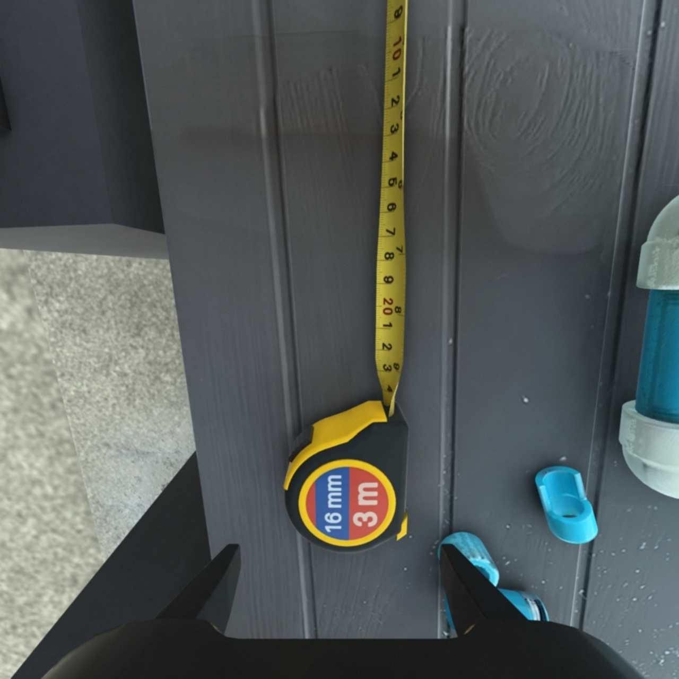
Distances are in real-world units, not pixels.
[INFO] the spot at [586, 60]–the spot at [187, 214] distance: 184 mm
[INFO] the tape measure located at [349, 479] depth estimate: 143 mm
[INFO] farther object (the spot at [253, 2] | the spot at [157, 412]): the spot at [157, 412]
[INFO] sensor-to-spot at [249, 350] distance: 166 mm
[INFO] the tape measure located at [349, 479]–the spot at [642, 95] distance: 208 mm
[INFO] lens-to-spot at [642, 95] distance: 144 mm
